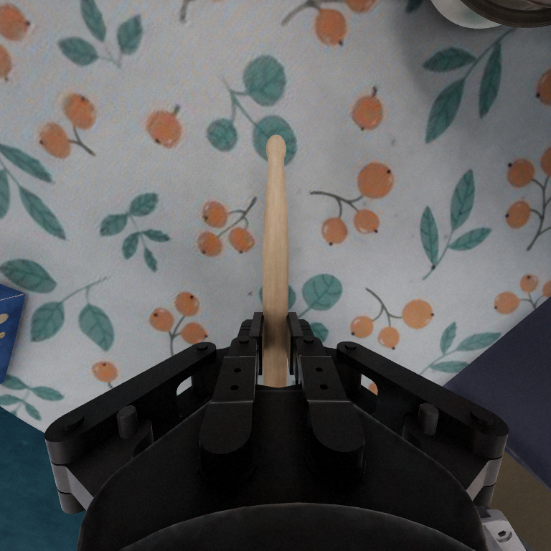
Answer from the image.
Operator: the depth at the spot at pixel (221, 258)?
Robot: 0.201 m from the camera.
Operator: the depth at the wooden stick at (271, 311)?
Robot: 0.144 m from the camera.
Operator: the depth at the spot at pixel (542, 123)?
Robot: 0.182 m from the camera.
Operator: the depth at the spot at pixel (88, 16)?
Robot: 0.161 m from the camera.
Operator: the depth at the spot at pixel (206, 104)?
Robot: 0.174 m from the camera.
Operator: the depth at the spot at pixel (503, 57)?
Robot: 0.171 m from the camera.
